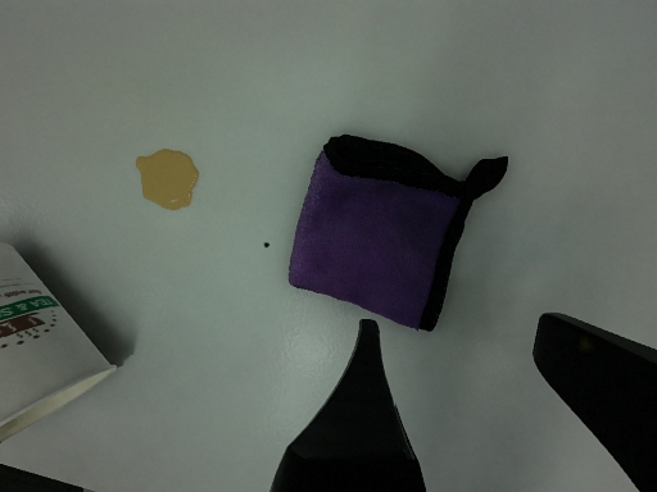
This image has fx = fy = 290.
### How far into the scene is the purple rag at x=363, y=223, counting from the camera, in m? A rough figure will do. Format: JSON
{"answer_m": 0.20}

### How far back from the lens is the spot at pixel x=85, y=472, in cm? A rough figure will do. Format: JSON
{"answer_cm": 24}

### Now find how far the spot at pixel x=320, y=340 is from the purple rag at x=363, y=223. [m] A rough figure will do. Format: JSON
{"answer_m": 0.10}

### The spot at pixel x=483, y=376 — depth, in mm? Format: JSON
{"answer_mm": 224}

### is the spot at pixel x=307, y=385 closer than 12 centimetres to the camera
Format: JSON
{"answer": false}

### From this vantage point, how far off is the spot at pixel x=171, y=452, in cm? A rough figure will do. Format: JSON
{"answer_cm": 24}

